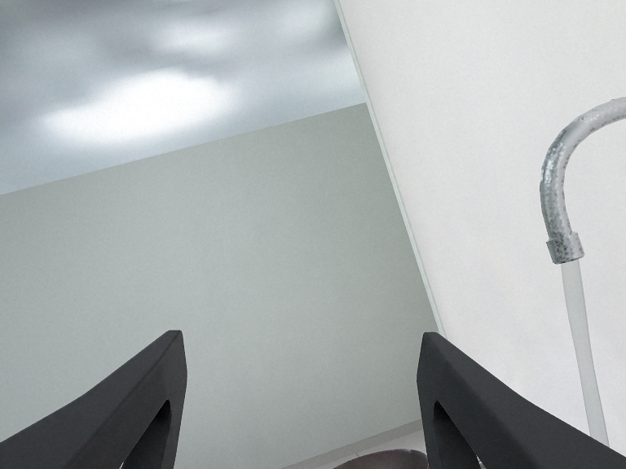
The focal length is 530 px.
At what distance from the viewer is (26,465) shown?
61 millimetres

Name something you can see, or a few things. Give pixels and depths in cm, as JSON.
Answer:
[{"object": "grey metallic tap", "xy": [552, 185], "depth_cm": 39.6}]

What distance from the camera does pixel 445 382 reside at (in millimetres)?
96

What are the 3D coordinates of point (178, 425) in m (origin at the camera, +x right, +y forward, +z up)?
(-0.028, 0.109, -0.040)

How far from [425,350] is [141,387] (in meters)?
0.058

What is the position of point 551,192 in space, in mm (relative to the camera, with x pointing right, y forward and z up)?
(179, 396, 31)

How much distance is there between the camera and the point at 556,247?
15.47 inches

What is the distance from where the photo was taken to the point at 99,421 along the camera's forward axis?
0.235 feet

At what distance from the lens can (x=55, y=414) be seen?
0.073 m

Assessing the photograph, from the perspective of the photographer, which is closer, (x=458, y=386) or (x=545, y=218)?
(x=458, y=386)

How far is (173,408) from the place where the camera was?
10.5 cm

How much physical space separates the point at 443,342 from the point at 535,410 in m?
0.030

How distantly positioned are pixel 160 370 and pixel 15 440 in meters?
0.030

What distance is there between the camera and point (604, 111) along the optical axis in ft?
1.313

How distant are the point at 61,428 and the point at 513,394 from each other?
6.6 centimetres

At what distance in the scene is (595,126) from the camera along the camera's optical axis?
401mm

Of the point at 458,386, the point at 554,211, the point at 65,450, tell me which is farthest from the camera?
the point at 554,211

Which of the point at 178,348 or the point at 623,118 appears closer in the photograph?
the point at 178,348
